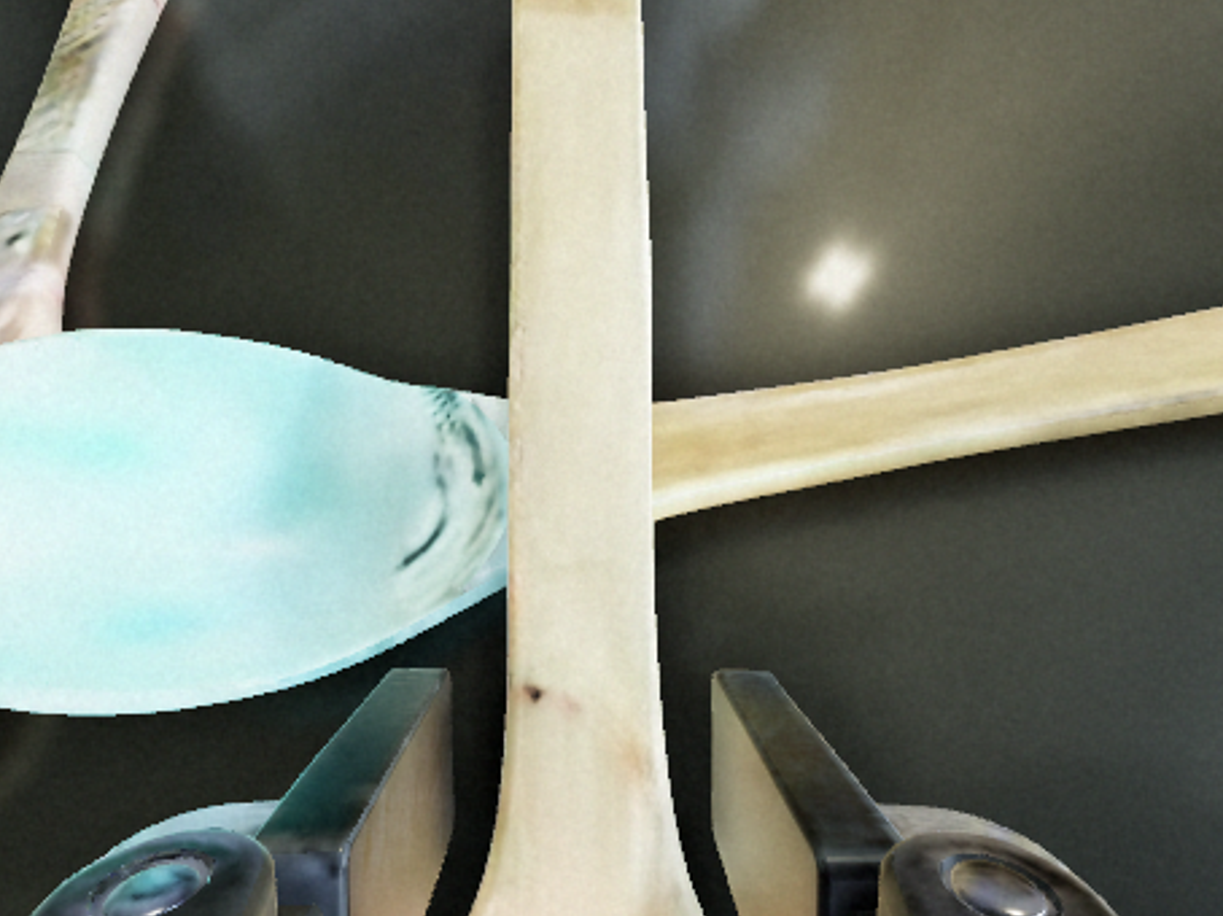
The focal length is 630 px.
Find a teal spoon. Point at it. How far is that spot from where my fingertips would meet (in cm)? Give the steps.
Where the fingertips would meet: pixel (580, 745), depth ≈ 8.1 cm
Teal spoon: pixel (286, 524), depth ≈ 10.9 cm
Forward = object depth − fingertip depth = 10.9 − 8.1 = 2.8 cm
Right of the fingertips ≈ -5.1 cm
Down from the fingertips ≈ -2.7 cm
Total distance = √(forward² + right² + down²) = √(2.8² + (-5.1)² + (-2.7)²) = 6.4 cm
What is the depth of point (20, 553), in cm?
8.8
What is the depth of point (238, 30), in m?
0.16
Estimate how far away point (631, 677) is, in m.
0.09
